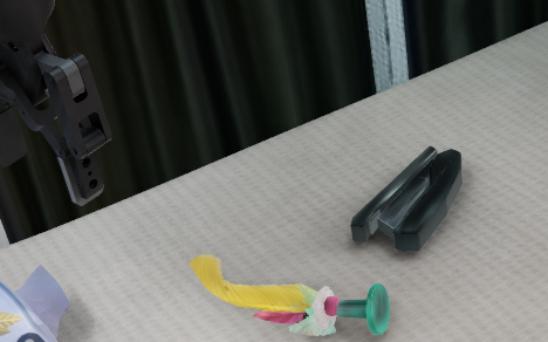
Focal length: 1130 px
Q: the depth at the yellow feather shuttlecock toy at (x=286, y=298) in inches? Return JSON.
A: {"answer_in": 33.3}
Q: How far off is the black stapler at (x=413, y=212) from whoever took this picture in inches? Return JSON.
A: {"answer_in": 34.8}
Q: camera to the surface at (x=381, y=197) distance pls
I need it in inches. Return JSON.
A: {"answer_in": 35.9}
Q: Depth to the surface at (x=422, y=226), please. I need it in inches. Return JSON.
A: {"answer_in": 34.3}
Q: How far does the camera sit from the surface at (x=255, y=187) in inches? Return JSON.
A: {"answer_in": 38.8}
